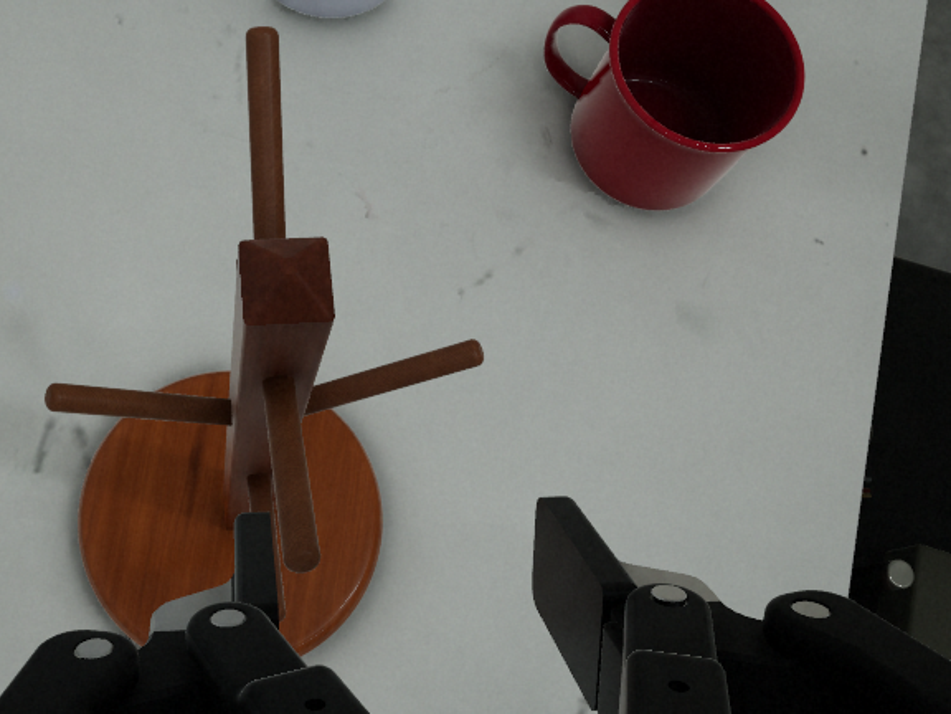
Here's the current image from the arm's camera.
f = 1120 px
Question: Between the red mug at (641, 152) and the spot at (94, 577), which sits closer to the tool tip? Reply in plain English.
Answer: closer: the spot at (94, 577)

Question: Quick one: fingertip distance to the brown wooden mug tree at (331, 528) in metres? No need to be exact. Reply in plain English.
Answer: 0.34 metres, roughly.

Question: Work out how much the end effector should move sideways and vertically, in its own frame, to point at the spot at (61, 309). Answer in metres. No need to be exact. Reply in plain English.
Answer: Aligning the claw with the spot at (61, 309) in the gripper's own frame takes 0.12 metres to the left and 0.05 metres down.

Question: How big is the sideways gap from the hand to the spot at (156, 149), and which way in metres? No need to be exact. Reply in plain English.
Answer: For the spot at (156, 149): 0.07 metres to the left.

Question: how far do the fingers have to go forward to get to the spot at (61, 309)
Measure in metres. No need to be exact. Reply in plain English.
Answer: Looks like 0.39 metres.

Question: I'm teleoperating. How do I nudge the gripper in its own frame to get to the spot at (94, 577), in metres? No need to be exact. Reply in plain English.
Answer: The TCP reaches the spot at (94, 577) after a tool-frame translation of 0.10 metres to the left, 0.16 metres down and 0.30 metres forward.

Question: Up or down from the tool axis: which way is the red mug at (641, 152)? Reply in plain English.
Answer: For pointing at the red mug at (641, 152), the required vertical shift in the tool frame is up.

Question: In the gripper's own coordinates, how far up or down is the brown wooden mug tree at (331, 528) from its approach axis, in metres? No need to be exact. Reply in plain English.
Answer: For the arm to point straight at the brown wooden mug tree at (331, 528), its up/down shift in gripper coordinates is 0.14 metres down.

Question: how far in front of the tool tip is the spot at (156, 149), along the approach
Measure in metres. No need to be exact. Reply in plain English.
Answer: The spot at (156, 149) is 0.44 metres ahead.

